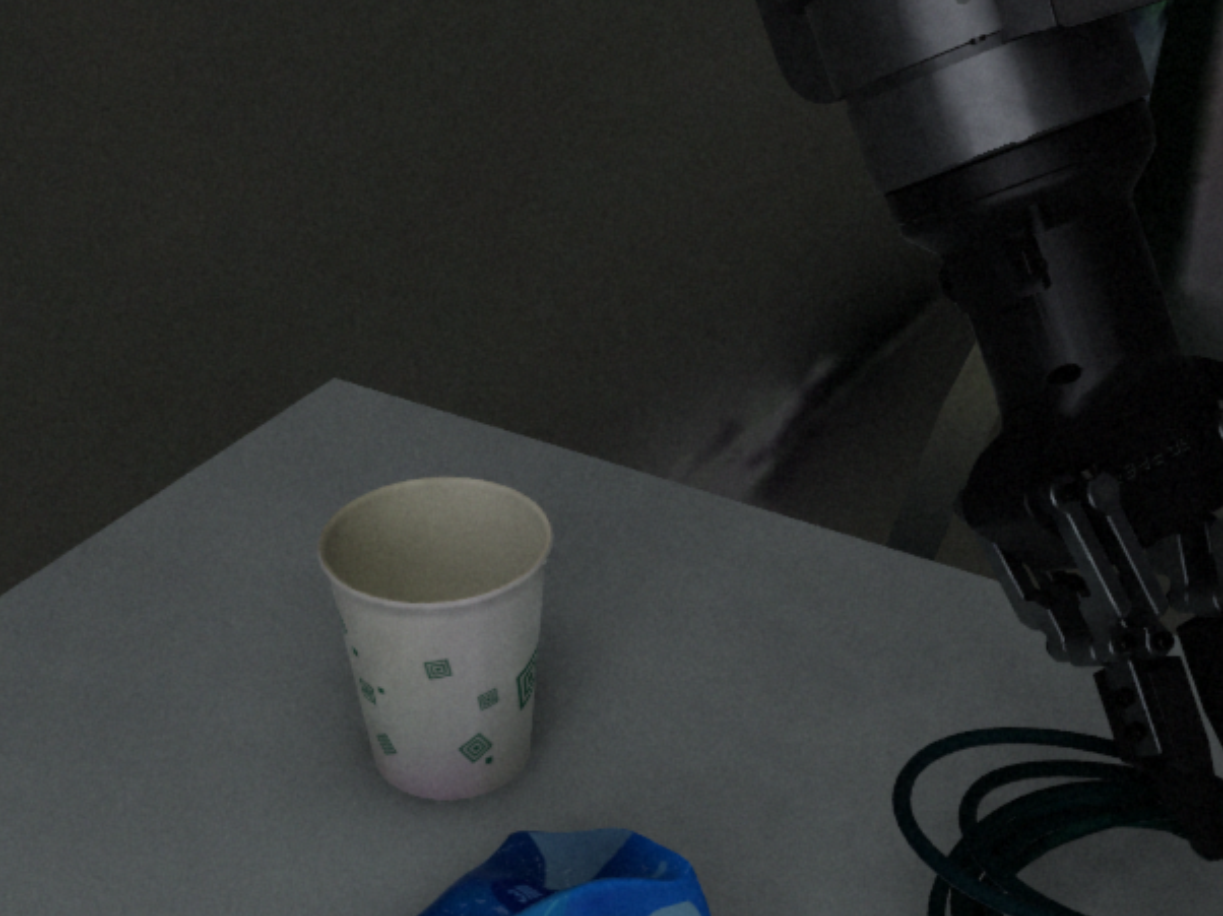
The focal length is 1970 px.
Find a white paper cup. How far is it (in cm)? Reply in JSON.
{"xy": [445, 675], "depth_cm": 59.7}
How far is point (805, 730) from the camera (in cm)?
65.1
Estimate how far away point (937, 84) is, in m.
0.490
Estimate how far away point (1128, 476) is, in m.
0.516
